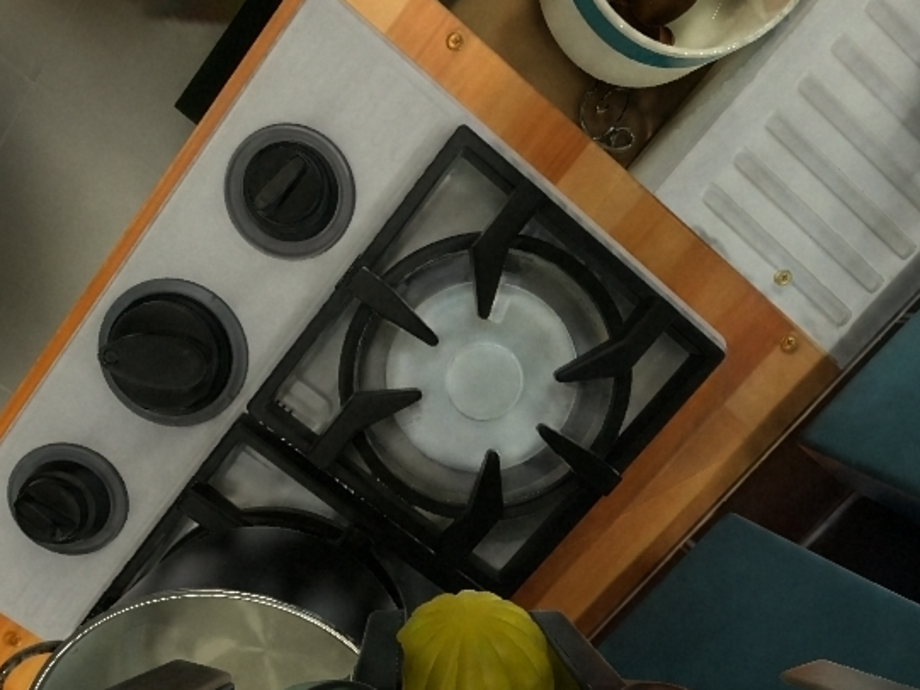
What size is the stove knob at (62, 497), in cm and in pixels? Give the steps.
True span ≈ 3.3 cm
Endpoints: (62, 460), (62, 543)
Span in pixels = 543 - 460 = 83 px
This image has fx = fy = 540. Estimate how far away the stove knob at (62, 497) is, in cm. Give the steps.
Depth = focal length × true span / span in pixels = 540 × 3.3 / 83 = 21.5 cm
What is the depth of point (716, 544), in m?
0.194
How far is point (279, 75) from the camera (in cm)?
20.3
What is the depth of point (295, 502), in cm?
23.5
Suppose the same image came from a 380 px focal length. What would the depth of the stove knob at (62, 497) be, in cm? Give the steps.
Depth = focal length × true span / span in pixels = 380 × 3.3 / 83 = 15.1 cm
